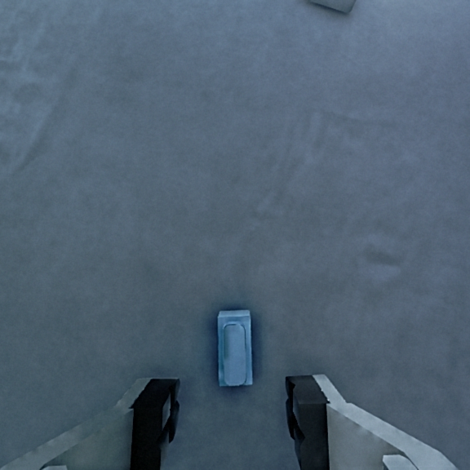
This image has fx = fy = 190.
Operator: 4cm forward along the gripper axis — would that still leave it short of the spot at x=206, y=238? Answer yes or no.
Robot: no
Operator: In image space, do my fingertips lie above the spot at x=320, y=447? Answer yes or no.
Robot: Yes.
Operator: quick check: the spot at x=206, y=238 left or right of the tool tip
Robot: Should be left.
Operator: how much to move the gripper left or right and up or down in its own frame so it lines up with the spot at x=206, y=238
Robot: Shift 1.6cm left and 6.3cm up.
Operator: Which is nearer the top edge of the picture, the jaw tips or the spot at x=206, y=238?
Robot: The spot at x=206, y=238 is nearer the top of the picture than the jaw tips.
